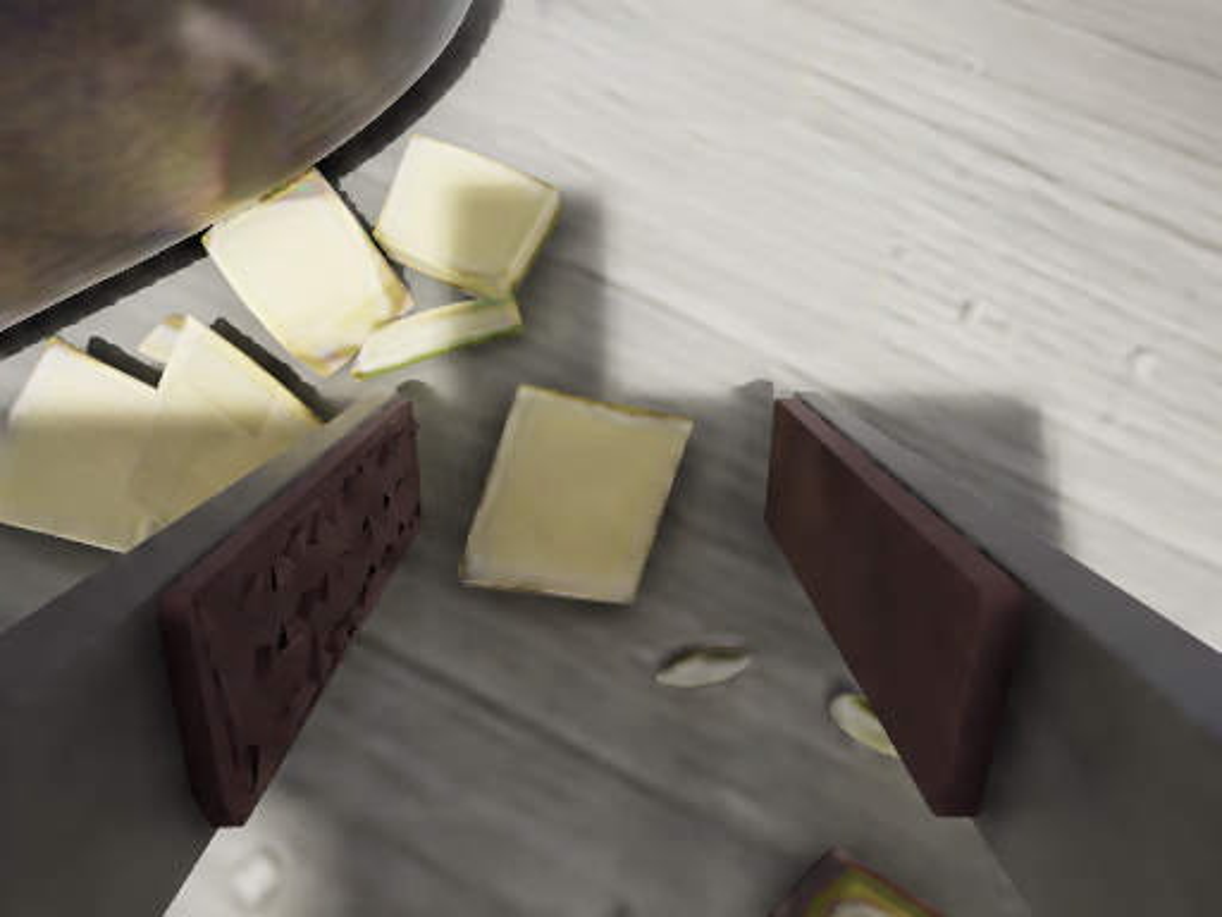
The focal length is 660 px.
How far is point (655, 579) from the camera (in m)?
0.106
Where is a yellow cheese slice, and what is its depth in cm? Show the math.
Location: (547, 514)
Edges: (542, 594), (606, 401)
Span in pixels = √((606 − 542)² + (594 − 401)²) = 203 px
True span ≈ 3.2 cm
Distance from the camera = focal length × true span / span in pixels = 660 × 3.2 / 203 = 10.4 cm
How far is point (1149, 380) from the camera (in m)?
0.117
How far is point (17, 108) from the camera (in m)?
0.069
